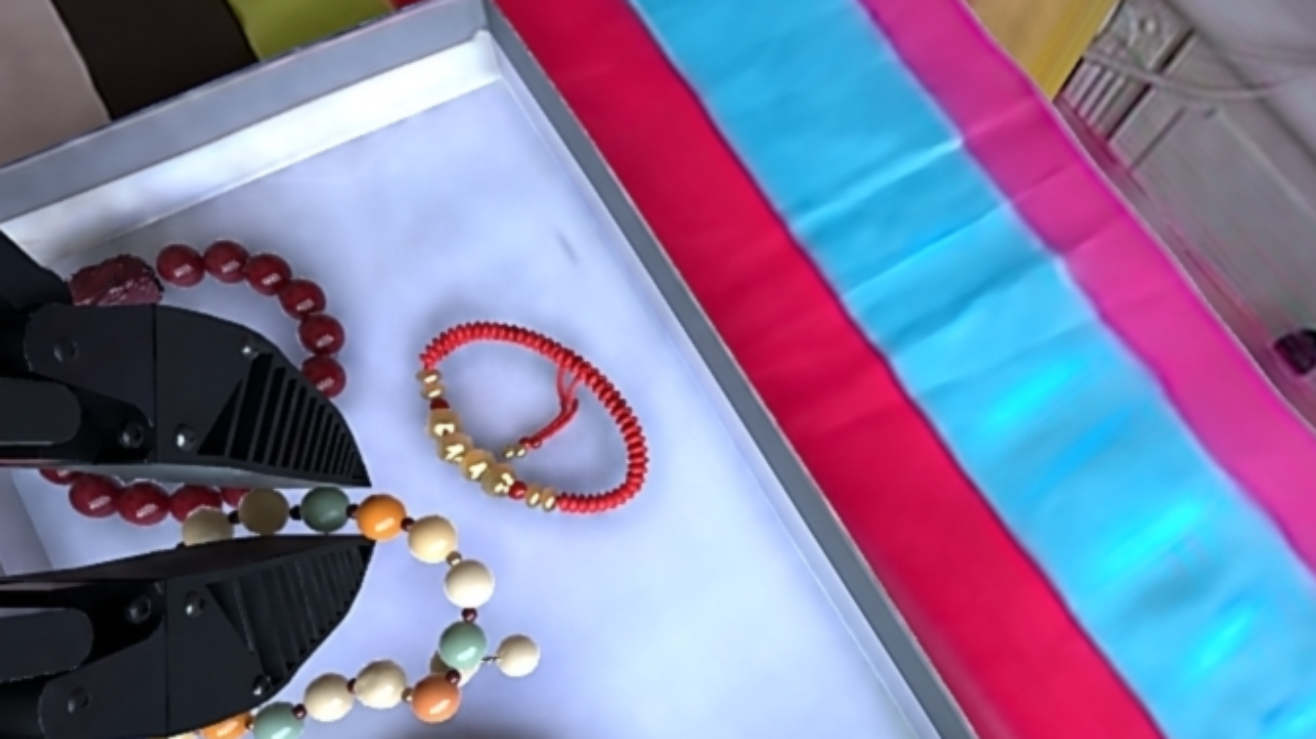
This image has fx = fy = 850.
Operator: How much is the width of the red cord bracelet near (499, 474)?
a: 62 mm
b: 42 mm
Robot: b
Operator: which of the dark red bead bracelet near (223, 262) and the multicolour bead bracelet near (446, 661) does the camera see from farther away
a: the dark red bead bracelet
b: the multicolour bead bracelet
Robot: a
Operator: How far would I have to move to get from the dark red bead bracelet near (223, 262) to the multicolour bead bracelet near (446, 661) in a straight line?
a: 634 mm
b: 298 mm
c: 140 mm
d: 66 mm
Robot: c
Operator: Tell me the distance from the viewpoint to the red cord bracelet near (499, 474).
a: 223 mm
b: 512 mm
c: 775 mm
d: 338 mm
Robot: a
